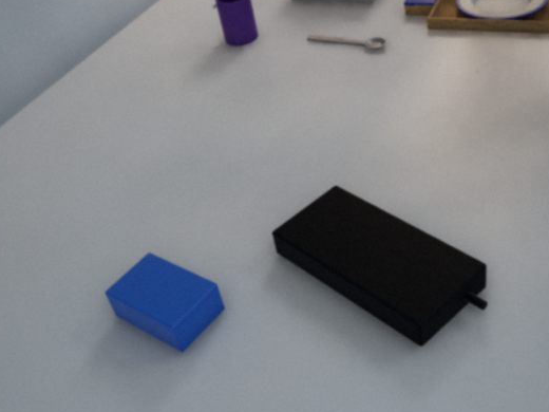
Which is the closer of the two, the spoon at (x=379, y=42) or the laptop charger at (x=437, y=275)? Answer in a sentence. Between the laptop charger at (x=437, y=275) and the spoon at (x=379, y=42), the nearer to the camera turns out to be the laptop charger.
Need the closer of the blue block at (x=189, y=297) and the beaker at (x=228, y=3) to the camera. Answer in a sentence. Of the blue block at (x=189, y=297) and the beaker at (x=228, y=3), the camera is closer to the blue block.
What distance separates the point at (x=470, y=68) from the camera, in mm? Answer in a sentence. From the viewpoint of this photo, the point at (x=470, y=68) is 934 mm away.
